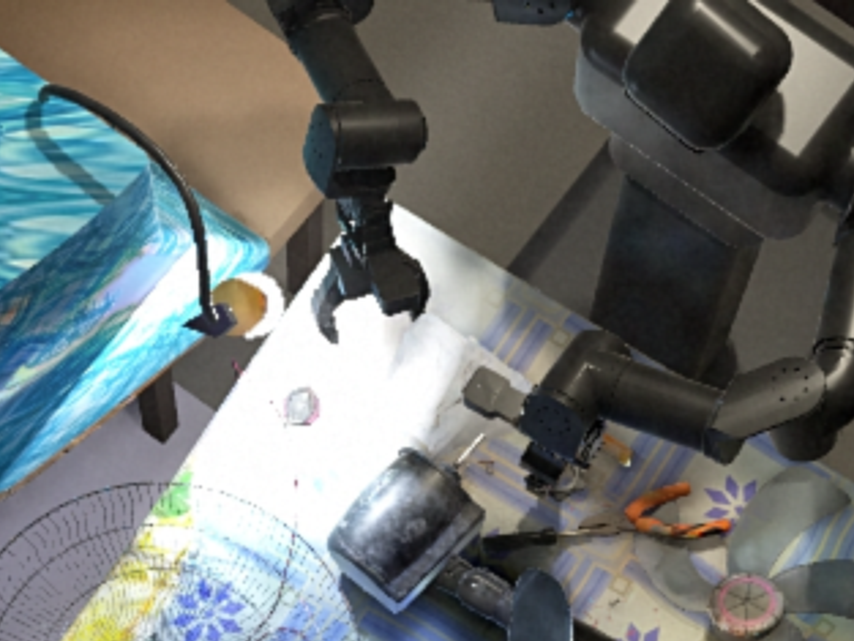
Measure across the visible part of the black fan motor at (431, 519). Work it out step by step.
Actual span ≈ 13.4 cm
Edge pixels: (382, 472), (460, 548)
Span in the image = √((460 - 382)² + (548 - 472)²) = 109 px
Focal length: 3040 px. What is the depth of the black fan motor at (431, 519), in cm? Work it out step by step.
Distance = focal length × actual span / span in the image = 3040 × 13.4 / 109 = 373.7 cm
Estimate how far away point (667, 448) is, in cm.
386.9
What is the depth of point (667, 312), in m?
4.109
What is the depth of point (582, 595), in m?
3.815
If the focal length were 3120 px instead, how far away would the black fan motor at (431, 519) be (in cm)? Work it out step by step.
Distance = focal length × actual span / span in the image = 3120 × 13.4 / 109 = 383.6 cm
